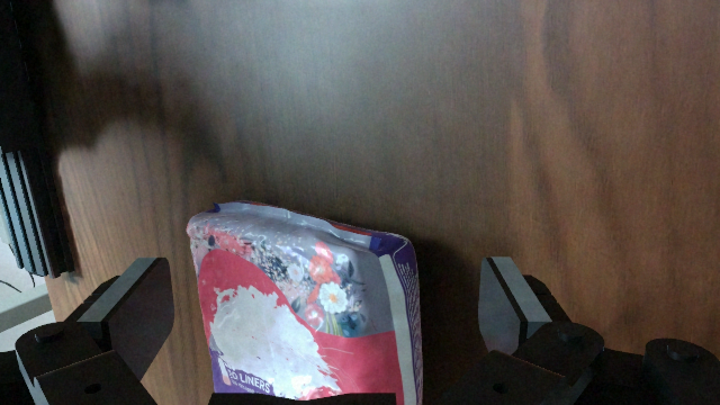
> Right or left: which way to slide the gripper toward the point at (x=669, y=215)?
From what I can see, right.
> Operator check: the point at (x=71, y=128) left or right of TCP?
Looks like left.
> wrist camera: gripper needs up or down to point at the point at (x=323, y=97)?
The gripper should go up.
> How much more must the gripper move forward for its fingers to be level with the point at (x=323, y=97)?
Roughly 14.6 cm ahead of the tips.
